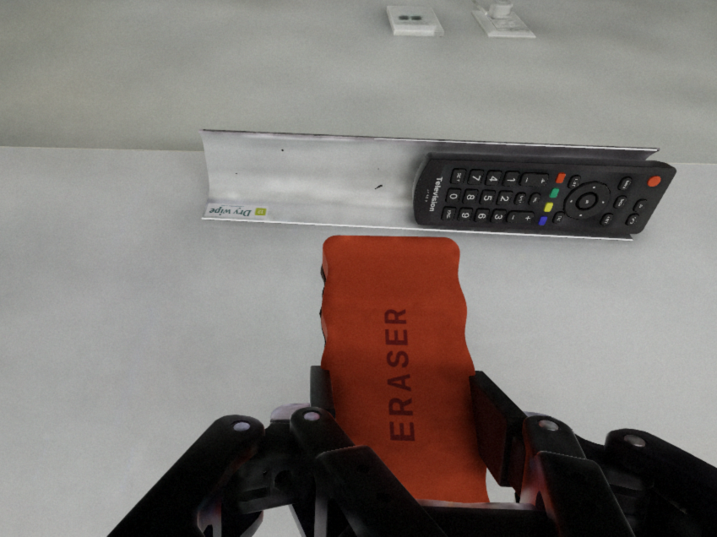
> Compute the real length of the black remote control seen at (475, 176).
about 163 mm
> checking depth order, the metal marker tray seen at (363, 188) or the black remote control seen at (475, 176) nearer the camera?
the black remote control
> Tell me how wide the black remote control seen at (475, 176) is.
about 53 mm
